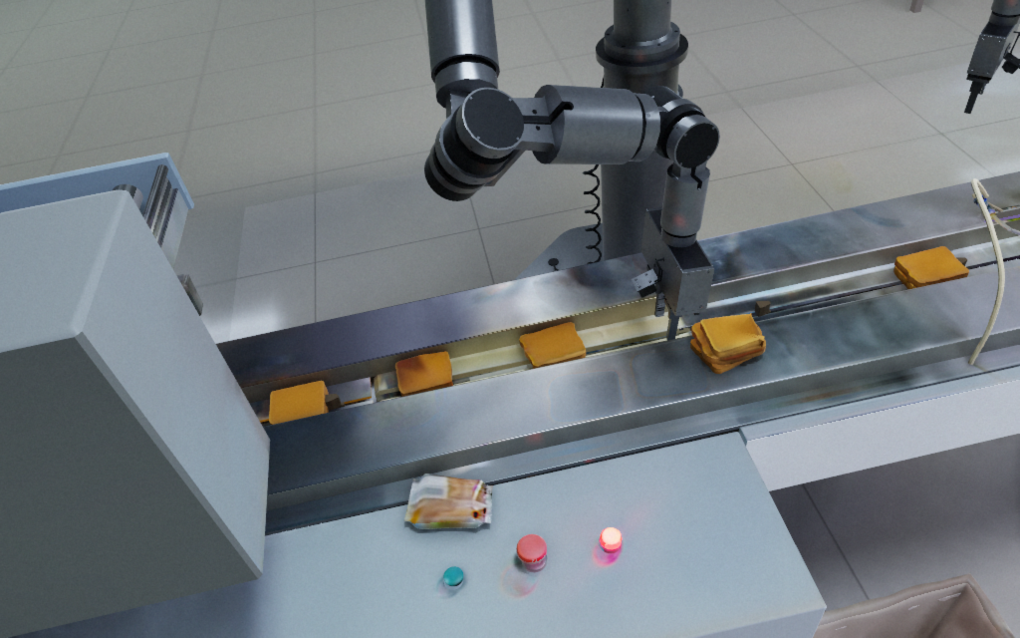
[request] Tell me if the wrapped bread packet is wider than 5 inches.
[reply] No.
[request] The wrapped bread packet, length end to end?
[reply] Roughly 4.4 inches.
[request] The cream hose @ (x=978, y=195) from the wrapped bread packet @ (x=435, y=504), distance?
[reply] Roughly 33.0 inches.
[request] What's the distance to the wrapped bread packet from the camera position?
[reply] Roughly 37.8 inches.
